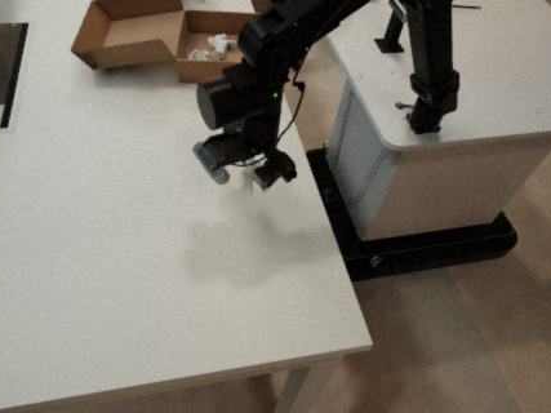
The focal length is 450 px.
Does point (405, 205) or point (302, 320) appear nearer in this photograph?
point (302, 320)

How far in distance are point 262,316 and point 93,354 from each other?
0.241 m

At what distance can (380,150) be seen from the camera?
1.283 meters

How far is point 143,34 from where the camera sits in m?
1.006

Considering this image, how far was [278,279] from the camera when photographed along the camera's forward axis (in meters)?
0.705

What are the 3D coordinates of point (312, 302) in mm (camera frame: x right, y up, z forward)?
(57, -147, 687)

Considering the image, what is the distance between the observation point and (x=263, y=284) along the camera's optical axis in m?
0.697

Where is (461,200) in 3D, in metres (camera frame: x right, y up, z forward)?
(0.581, 0.018, 1.426)

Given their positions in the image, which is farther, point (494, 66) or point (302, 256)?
point (494, 66)

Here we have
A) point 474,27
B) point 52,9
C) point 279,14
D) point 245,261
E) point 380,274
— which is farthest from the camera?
point 380,274

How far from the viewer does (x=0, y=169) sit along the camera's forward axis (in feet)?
2.559

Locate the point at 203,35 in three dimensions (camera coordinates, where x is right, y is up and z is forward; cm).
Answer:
(-17.8, 42.0, 109.3)

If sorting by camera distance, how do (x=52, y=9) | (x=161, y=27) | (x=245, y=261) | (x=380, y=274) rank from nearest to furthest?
1. (x=245, y=261)
2. (x=161, y=27)
3. (x=52, y=9)
4. (x=380, y=274)

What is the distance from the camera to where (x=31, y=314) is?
0.628 meters

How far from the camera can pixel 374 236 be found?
148.4 cm

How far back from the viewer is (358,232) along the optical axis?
1.508m

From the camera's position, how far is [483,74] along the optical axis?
1105mm

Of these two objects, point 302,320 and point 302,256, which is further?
point 302,256

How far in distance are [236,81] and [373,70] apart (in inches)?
23.69

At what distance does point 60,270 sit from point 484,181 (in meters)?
1.193

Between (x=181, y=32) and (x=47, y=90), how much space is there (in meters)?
0.316

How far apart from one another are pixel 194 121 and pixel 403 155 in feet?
1.858

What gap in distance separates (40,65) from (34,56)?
1.55 inches
